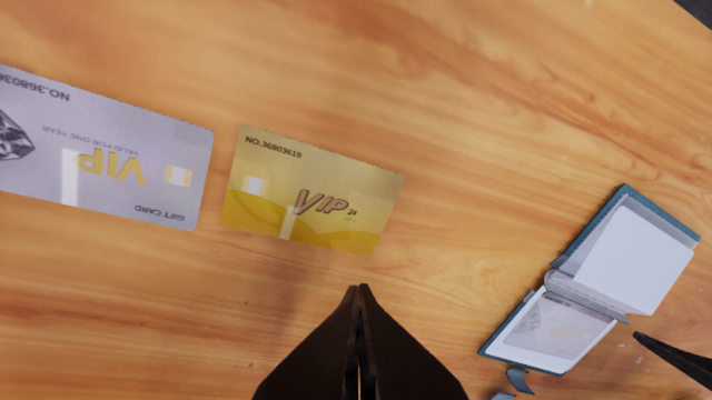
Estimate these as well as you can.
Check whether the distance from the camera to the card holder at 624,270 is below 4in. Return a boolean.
false
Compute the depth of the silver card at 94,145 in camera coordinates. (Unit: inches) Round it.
I'd estimate 5in.
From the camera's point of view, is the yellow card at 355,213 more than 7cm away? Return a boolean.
true
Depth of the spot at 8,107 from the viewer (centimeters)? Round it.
I'd estimate 11cm.
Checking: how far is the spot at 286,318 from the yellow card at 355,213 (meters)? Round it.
Estimated: 0.08m.
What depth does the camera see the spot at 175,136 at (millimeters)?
It's 127mm away.
